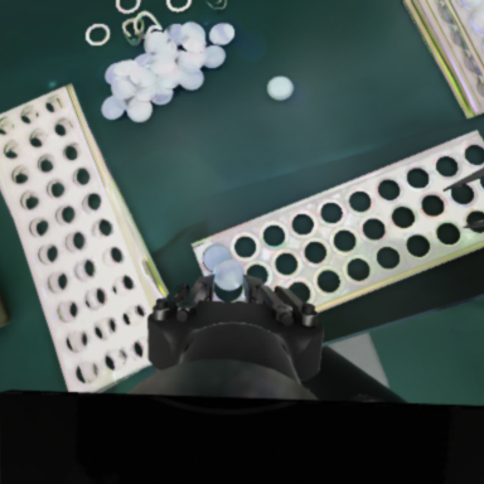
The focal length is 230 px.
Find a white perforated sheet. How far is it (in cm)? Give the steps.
Pixel: (59, 329)
Edges: (25, 255), (125, 223)
Apparent span = √((125 - 25)² + (255 - 223)²) = 105 px
Physical span ≈ 12.6 cm
Distance from the camera = focal length · physical span / apparent span = 230 · 12.6 / 105 = 27.6 cm
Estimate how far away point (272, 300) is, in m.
0.136
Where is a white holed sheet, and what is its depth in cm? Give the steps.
Pixel: (265, 256)
Edges: (341, 185), (381, 287)
Apparent span = √((381 - 341)² + (287 - 185)²) = 110 px
Physical span ≈ 12.1 cm
Distance from the camera = focal length · physical span / apparent span = 230 · 12.1 / 110 = 25.3 cm
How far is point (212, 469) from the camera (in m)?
0.015
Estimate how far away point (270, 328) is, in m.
0.118
